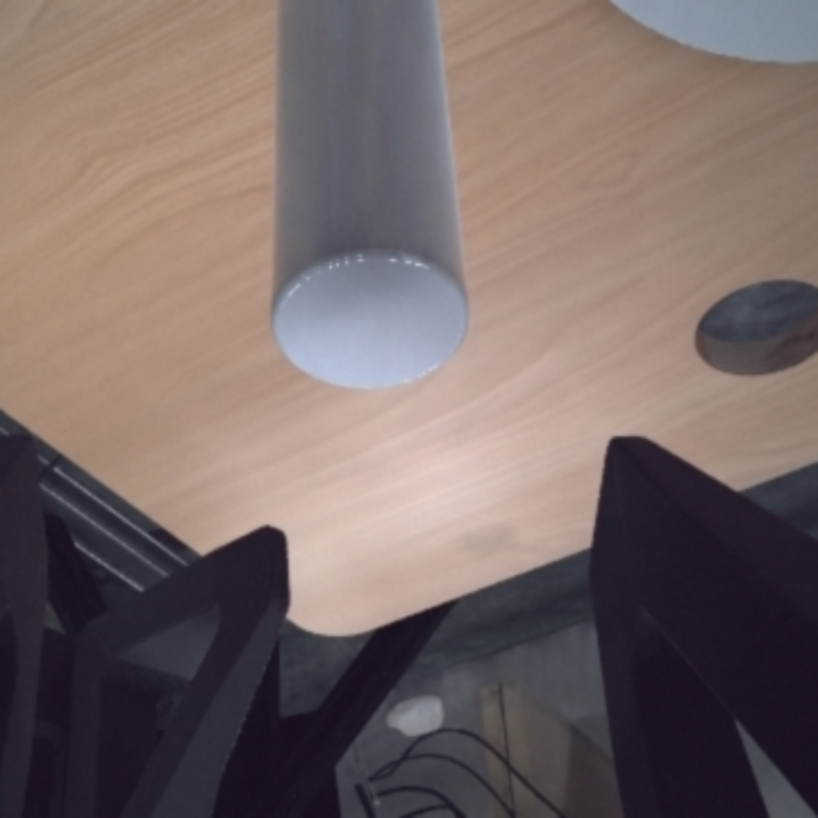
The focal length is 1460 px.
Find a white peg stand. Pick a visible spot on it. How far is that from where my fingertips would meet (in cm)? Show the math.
Where the fingertips would meet: pixel (319, 498), depth ≈ 11.8 cm
White peg stand: pixel (351, 71), depth ≈ 16.0 cm
Ahead = object depth - fingertip depth = 16.0 - 11.8 = 4.2 cm
Right of the fingertips ≈ 0.5 cm
Down from the fingertips ≈ -4.4 cm
Distance = √(ahead² + right² + down²) = √(4.2² + 0.5² + (-4.4)²) = 6.1 cm
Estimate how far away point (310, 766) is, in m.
1.525
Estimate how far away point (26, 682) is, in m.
0.110
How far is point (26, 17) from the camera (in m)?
0.423
